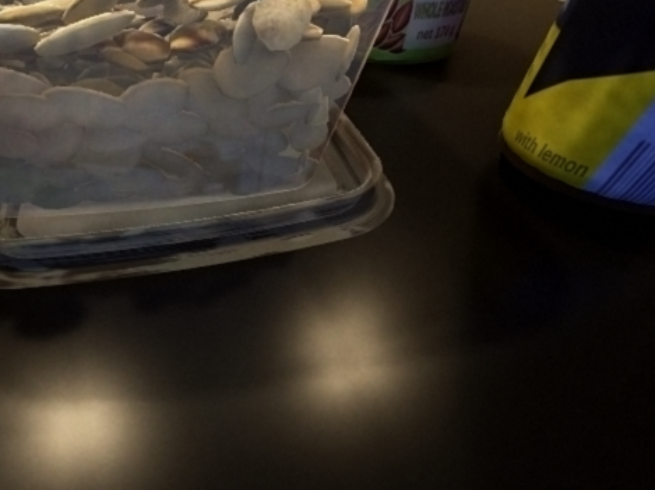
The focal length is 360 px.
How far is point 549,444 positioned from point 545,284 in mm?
42

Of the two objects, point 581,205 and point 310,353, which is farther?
point 581,205

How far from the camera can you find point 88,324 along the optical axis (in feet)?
0.225

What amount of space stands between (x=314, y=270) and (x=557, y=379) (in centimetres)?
5.4

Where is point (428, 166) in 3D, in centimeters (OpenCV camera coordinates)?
(3.0, -2.5, 13.8)

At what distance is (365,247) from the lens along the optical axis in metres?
0.102

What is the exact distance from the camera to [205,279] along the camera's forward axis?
0.084m

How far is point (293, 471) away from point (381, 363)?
0.028m

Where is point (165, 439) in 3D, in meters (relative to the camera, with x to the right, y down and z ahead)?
(-0.029, 0.035, 0.056)

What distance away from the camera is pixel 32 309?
6.8cm

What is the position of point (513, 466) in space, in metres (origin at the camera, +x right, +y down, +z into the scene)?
(0.030, 0.039, 0.067)

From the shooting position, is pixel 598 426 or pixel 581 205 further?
pixel 581 205

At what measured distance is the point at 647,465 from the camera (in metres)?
0.072

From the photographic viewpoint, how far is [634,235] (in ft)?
0.406

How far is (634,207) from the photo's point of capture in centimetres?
11.2

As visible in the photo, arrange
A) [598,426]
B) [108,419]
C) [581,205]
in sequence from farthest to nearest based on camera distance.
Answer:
[581,205]
[598,426]
[108,419]

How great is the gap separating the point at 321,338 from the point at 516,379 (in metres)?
0.039

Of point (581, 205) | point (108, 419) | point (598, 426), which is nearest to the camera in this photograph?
point (108, 419)

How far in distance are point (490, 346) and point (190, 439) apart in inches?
2.56

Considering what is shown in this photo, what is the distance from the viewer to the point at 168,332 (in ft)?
0.233

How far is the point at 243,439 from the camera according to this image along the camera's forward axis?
0.059m
